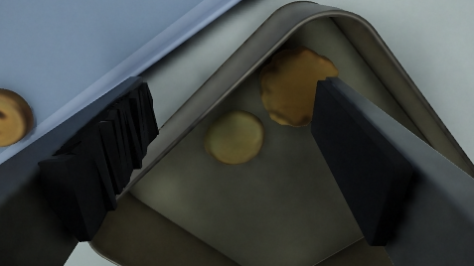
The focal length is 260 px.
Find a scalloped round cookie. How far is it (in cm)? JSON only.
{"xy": [281, 100], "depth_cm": 14.9}
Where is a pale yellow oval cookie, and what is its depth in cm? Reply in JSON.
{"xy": [245, 140], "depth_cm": 16.8}
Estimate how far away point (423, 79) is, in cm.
16.2
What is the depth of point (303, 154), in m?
0.182
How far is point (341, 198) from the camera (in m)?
0.199
